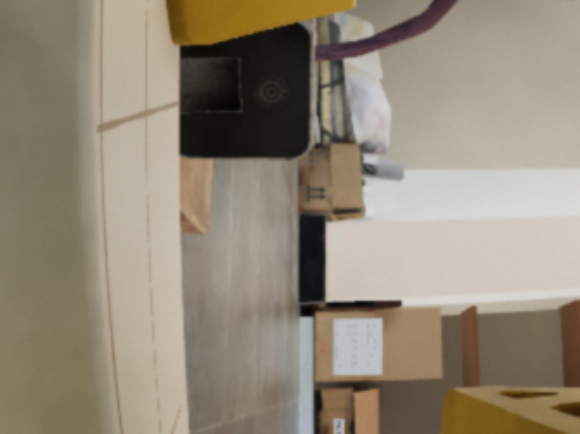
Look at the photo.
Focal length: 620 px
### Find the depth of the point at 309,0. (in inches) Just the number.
4

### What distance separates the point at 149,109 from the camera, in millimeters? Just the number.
68

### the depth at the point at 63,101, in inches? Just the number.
2

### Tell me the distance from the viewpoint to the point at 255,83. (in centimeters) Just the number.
17

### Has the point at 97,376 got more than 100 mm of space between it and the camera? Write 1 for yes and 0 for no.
0

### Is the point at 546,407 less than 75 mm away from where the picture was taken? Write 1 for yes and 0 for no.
1

